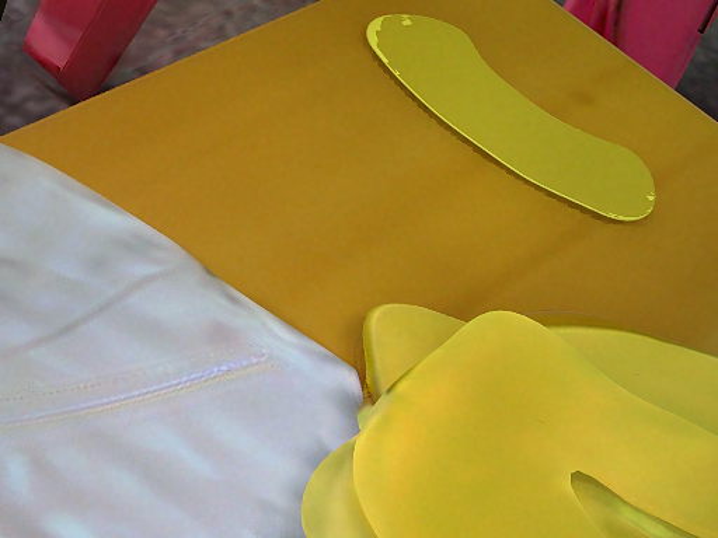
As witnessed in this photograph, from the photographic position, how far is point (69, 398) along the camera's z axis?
0.51 meters

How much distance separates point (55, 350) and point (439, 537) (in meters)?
0.10

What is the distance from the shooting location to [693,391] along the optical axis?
583 millimetres

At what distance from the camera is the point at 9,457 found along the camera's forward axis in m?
0.49

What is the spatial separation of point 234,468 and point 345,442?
0.102 feet

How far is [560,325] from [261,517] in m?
0.12

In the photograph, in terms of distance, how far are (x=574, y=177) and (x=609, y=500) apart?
0.479 feet

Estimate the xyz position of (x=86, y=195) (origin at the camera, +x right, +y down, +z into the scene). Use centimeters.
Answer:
(-6.8, -1.8, 56.5)

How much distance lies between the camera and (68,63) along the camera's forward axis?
4.744 ft

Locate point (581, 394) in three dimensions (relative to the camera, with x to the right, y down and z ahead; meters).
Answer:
(0.054, 0.031, 0.554)

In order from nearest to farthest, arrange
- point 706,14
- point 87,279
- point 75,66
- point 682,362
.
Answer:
point 87,279
point 682,362
point 706,14
point 75,66

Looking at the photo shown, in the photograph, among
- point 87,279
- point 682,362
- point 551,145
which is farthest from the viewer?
point 551,145

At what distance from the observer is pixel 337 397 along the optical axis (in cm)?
54.0

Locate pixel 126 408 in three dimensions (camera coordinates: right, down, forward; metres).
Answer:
(-0.053, 0.032, 0.514)

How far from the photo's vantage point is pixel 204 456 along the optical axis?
0.51 metres

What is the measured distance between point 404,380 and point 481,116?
146mm

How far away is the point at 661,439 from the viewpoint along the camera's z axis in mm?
551

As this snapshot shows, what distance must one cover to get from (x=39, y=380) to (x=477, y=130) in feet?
0.63

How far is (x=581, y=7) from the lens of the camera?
122.9cm

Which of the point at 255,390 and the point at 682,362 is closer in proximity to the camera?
the point at 255,390

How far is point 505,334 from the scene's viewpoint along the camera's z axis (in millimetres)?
562

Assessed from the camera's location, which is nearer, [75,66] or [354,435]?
[354,435]
